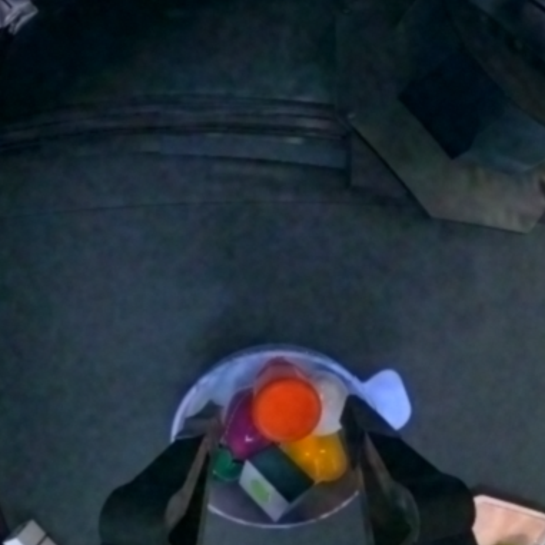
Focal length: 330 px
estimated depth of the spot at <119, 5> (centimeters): 22
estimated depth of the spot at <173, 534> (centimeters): 9
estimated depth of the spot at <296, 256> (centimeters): 22
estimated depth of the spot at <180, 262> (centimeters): 22
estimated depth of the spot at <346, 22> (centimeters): 18
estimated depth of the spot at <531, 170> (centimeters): 19
